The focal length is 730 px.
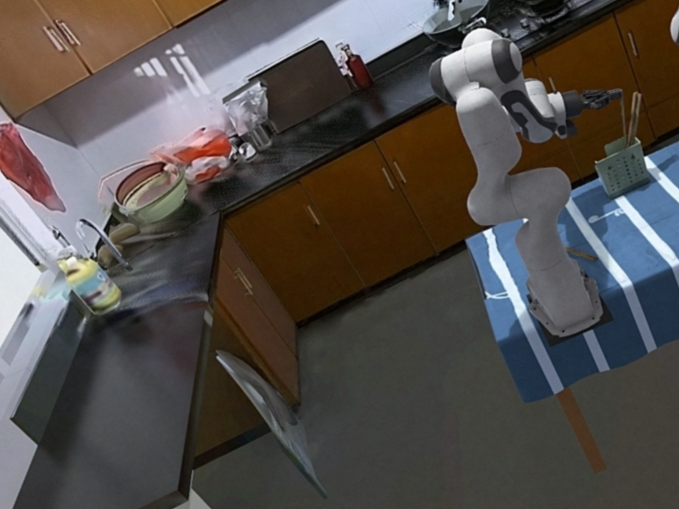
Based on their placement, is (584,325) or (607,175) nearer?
(584,325)

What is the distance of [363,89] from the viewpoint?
3641 mm

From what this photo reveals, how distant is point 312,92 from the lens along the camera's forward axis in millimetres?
3656

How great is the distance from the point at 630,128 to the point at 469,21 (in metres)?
1.294

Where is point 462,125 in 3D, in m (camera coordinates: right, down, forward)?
(0.280, -0.292, 1.634)

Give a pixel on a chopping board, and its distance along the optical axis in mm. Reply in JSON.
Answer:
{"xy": [295, 92], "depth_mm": 3658}

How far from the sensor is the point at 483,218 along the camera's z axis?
176.6cm

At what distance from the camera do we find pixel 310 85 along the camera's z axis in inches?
143.62

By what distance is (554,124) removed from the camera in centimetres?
192.3

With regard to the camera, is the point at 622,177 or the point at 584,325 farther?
the point at 622,177

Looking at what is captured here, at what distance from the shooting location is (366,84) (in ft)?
11.897

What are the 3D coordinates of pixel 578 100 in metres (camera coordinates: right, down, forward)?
(0.678, -0.436, 2.021)

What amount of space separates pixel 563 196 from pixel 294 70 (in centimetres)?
223.4

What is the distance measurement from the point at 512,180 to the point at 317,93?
2.104m

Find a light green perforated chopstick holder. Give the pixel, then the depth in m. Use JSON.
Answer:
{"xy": [615, 148], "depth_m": 2.146}

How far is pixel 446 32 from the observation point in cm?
321.3

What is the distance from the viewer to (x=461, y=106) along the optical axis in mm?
1611

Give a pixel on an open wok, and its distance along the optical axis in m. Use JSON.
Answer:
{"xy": [447, 33], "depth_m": 3.216}

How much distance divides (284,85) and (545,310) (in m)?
2.198

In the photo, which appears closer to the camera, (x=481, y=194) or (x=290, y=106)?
(x=481, y=194)
